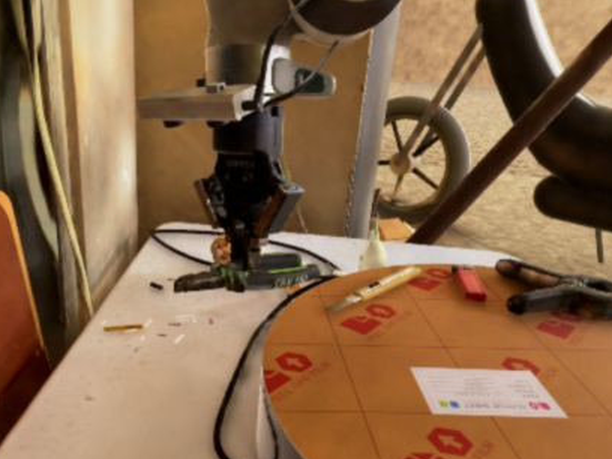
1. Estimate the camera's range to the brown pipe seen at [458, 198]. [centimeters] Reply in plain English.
Relative to the camera, the brown pipe seen at [458, 198] sits at a depth of 101.6 centimetres.
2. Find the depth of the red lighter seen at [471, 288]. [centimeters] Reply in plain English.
The camera is separated from the red lighter seen at [471, 288] by 65.4 centimetres.
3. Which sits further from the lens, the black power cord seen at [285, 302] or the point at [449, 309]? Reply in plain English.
Between the point at [449, 309] and the black power cord seen at [285, 302], the greater distance from the camera belongs to the black power cord seen at [285, 302].
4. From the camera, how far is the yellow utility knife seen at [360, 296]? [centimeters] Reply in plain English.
The camera is separated from the yellow utility knife seen at [360, 296] by 61.8 centimetres.
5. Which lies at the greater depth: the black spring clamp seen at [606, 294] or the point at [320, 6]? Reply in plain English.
Seen from the camera, of the black spring clamp seen at [606, 294] and the point at [320, 6] the further one is the black spring clamp seen at [606, 294].
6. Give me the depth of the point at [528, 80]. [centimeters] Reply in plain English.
From the viewpoint of this photo, the point at [528, 80] is 208.0 centimetres away.
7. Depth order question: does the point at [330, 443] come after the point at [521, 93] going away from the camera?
No.
